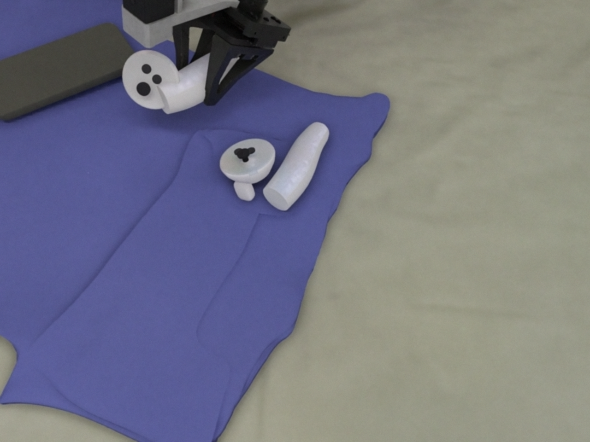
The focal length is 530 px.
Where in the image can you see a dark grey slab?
(30, 72)

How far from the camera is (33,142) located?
1.792 ft

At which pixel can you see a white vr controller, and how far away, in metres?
[168, 86], 0.488 metres

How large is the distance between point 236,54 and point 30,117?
25.0cm

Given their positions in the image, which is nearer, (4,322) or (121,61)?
(4,322)

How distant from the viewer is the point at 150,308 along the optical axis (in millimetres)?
461

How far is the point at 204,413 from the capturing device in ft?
1.383

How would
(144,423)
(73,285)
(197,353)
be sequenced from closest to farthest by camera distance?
(144,423) → (197,353) → (73,285)

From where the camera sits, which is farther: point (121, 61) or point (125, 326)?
point (121, 61)

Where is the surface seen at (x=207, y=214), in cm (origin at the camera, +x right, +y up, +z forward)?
(-8.5, 0.6, 51.0)

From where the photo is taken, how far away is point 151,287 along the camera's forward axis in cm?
47.1

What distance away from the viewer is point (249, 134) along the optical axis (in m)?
0.559

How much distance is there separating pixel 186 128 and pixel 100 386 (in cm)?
27.5

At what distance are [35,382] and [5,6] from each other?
0.468 meters

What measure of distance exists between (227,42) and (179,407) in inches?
12.03

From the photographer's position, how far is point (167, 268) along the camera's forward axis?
0.480m

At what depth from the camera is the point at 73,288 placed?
0.475 m

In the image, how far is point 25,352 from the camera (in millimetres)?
439

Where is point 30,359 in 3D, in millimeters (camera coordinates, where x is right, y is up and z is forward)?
(-219, -114, 437)
